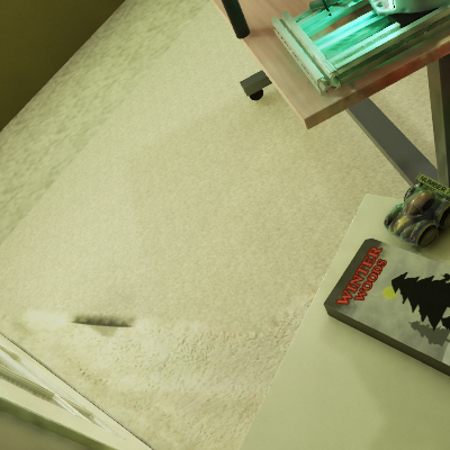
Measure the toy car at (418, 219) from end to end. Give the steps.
True size ≈ 8.4 cm
Edges: (401, 241), (446, 186)
Size in pixels = sqrt((446 - 401)^2 + (241 - 186)^2) = 71 px
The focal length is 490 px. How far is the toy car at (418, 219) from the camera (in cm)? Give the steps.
Distance from the camera = focal length * true size / size in pixels = 490 * 8.4 / 71 = 58.0 cm
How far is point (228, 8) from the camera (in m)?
1.056
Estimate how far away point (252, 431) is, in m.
0.556
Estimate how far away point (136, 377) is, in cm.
155.6
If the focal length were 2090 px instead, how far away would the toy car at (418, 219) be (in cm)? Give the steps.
Distance from the camera = focal length * true size / size in pixels = 2090 * 8.4 / 71 = 247.3 cm
